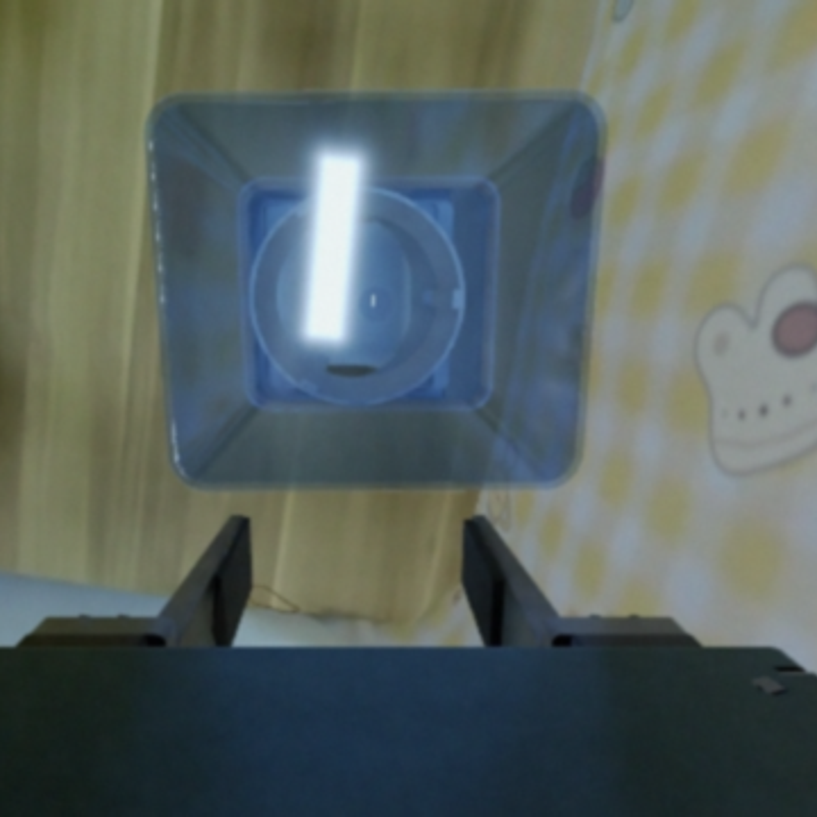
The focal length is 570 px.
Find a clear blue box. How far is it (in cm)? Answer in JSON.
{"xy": [418, 368], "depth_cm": 14.2}
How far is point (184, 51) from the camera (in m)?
0.407
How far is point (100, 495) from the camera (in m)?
0.474
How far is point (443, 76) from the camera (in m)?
0.410
